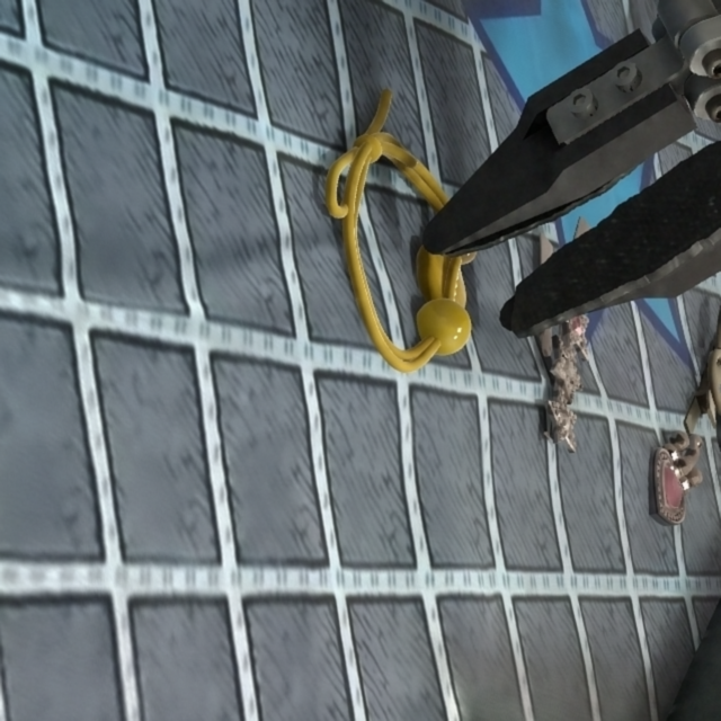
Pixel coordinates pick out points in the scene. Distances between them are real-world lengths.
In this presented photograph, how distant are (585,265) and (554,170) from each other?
0.045 metres

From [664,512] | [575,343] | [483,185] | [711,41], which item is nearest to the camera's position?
[711,41]

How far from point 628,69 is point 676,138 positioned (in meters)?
0.017

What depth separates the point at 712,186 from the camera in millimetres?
544

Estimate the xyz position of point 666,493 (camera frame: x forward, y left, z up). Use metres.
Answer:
(0.637, -0.074, -0.032)

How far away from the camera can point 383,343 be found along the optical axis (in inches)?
19.94

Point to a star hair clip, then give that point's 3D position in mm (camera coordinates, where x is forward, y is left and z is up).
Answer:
(570, 379), at (585, -47, -4)

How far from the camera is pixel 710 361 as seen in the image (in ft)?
2.255

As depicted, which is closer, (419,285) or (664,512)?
(419,285)

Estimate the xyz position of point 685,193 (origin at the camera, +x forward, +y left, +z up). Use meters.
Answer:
(0.547, -0.068, 0.035)

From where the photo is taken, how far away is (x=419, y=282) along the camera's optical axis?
0.535 m

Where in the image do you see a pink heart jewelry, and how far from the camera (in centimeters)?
[666, 484], 63.8 centimeters

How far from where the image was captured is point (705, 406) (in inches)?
26.97

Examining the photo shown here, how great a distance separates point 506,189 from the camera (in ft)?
1.708

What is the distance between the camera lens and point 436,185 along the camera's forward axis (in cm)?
54.7

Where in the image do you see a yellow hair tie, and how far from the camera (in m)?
[445, 306], 0.525 m

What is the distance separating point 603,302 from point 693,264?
0.020m

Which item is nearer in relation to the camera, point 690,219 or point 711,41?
point 711,41

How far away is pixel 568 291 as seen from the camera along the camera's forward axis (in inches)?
21.68

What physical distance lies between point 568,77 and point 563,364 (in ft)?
0.284
